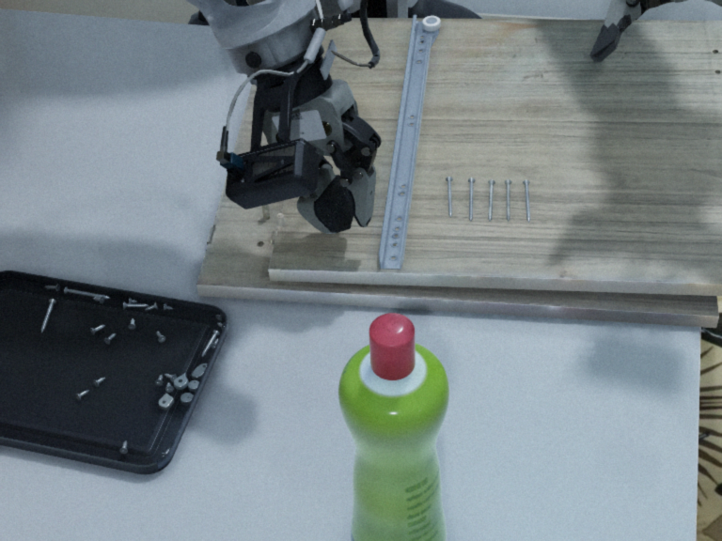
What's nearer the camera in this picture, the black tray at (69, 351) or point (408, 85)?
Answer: The black tray at (69, 351).
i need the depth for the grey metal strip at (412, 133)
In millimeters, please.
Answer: 1187 mm.
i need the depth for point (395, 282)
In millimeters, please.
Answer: 1075 mm.
